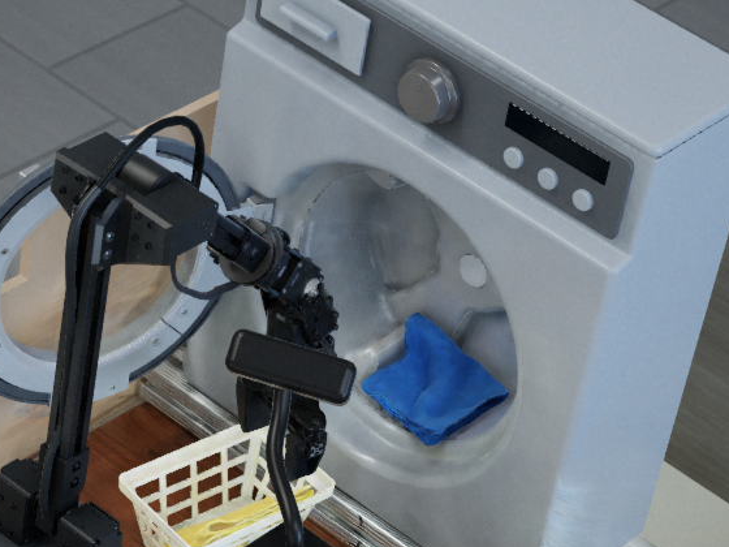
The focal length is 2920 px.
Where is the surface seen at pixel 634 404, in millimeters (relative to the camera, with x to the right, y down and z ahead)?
(203, 98, 2198)

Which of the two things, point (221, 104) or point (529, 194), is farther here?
point (221, 104)

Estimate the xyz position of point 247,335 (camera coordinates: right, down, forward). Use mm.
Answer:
(-72, 38, 1796)

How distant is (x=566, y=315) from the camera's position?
82.36 inches

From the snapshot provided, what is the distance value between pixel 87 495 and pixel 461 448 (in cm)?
31.1

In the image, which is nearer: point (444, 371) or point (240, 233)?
point (240, 233)

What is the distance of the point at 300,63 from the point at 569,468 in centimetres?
36.2

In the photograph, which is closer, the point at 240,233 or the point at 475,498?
the point at 240,233

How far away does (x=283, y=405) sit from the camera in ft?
5.866

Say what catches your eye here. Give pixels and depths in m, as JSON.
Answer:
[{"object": "blue rag", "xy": [428, 377], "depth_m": 2.340}, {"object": "washing machine dial", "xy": [426, 82], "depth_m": 2.089}, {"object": "washing machine soap drawer", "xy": [331, 35], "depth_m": 2.146}]

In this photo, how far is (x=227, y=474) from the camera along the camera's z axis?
2.347m

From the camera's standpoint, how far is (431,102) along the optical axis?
6.866 ft

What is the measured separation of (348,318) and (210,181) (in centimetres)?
20.0

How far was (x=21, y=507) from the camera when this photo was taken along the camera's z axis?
6.576 ft

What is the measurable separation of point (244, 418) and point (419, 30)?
13.27 inches

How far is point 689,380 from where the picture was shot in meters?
2.562

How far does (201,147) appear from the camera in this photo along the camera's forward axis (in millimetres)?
1918

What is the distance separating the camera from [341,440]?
2.318 m
